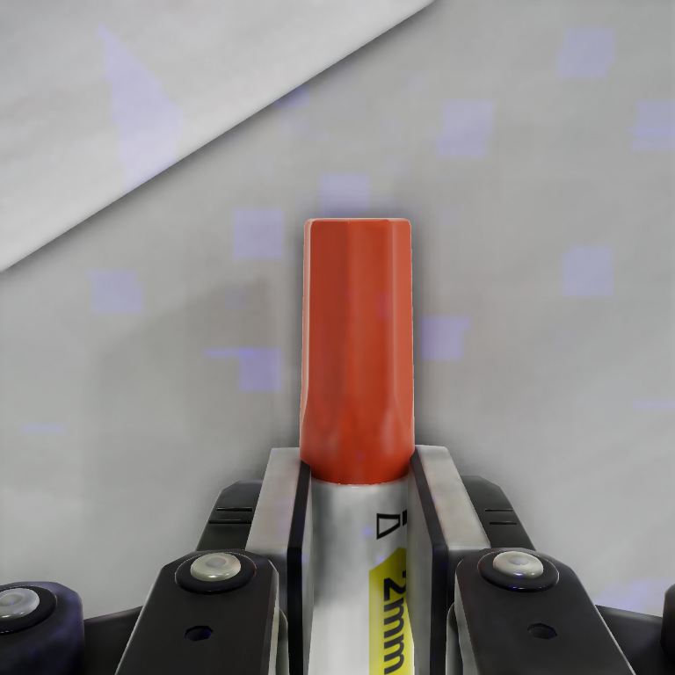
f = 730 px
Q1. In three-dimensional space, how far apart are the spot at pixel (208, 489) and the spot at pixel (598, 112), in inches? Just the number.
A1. 3.6

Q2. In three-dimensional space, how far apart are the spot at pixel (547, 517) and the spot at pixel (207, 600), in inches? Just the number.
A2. 3.2

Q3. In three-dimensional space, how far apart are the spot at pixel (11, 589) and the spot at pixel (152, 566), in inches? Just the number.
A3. 2.7

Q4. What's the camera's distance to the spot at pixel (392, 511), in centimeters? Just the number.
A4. 10.5

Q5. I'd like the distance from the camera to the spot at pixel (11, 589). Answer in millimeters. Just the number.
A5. 67

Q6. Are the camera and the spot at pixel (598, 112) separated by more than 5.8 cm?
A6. Yes

